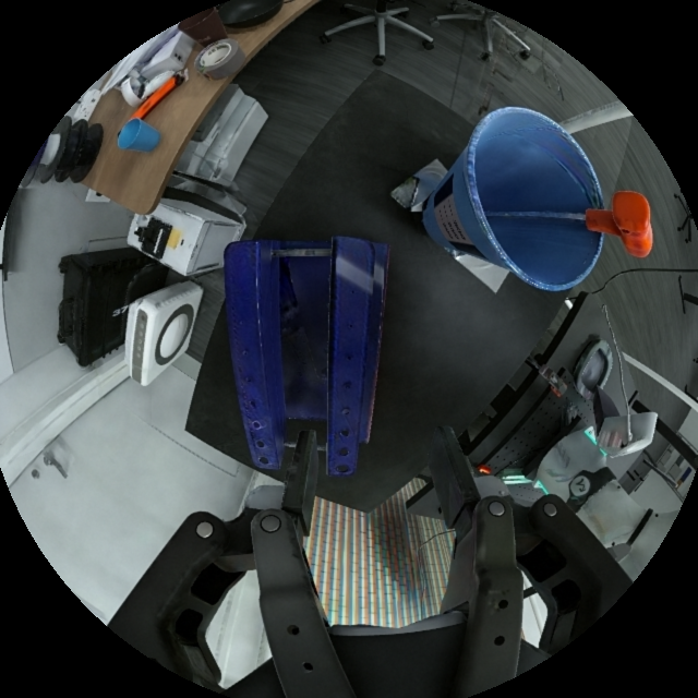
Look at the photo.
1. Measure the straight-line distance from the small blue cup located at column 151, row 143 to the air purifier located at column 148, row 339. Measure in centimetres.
Approximately 75.7 centimetres
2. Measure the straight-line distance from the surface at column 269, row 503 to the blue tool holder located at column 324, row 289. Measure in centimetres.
Approximately 18.9 centimetres
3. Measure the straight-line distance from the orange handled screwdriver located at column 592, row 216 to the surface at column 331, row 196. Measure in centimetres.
Approximately 19.5 centimetres
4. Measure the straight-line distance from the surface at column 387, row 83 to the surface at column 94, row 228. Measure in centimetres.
Approximately 130.6 centimetres
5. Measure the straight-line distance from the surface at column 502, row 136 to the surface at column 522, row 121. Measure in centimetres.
Approximately 2.0 centimetres
